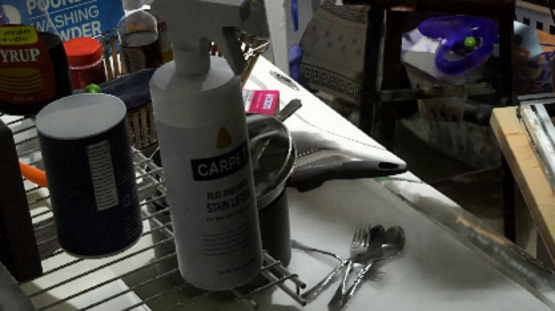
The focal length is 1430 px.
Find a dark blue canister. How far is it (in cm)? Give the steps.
Pixel: (101, 206)
Opposite edges: (50, 205), (138, 188)
Apparent size = √((138 − 50)² + (205 − 188)²) = 90 px
Physical size ≈ 8.4 cm
Distance = focal length × physical size / apparent size = 1430 × 8.4 / 90 = 133.5 cm
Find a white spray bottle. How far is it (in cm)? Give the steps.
Pixel: (193, 112)
Opposite edges: (165, 179), (252, 167)
Apparent size = √((252 − 165)² + (179 − 167)²) = 88 px
Physical size ≈ 7.9 cm
Distance = focal length × physical size / apparent size = 1430 × 7.9 / 88 = 128.4 cm
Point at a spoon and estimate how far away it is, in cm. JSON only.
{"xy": [390, 250], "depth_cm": 191.2}
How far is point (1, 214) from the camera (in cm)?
91.1
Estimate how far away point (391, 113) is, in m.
3.645
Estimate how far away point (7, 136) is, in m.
0.888
